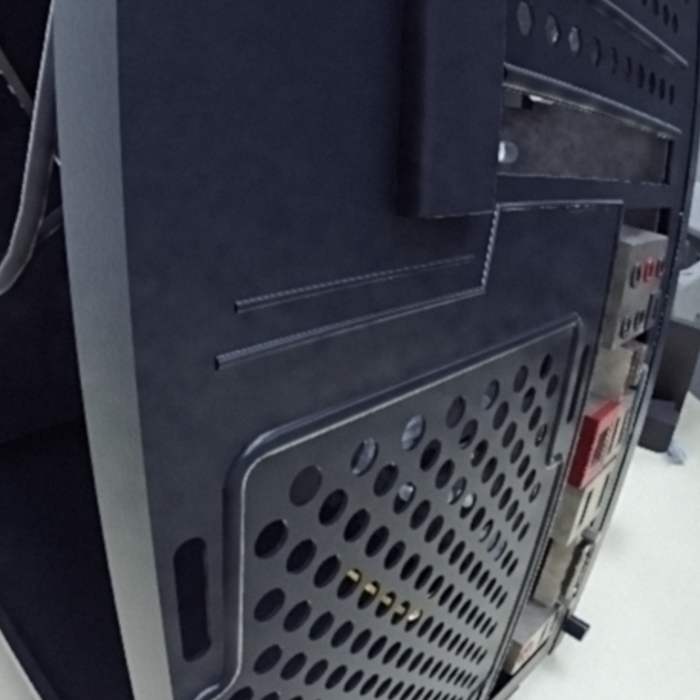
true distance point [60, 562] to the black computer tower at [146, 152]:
0.271m
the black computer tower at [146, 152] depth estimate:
0.048m
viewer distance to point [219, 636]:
0.072m
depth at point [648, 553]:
0.312m
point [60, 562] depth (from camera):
0.261m
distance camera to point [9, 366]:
0.319m
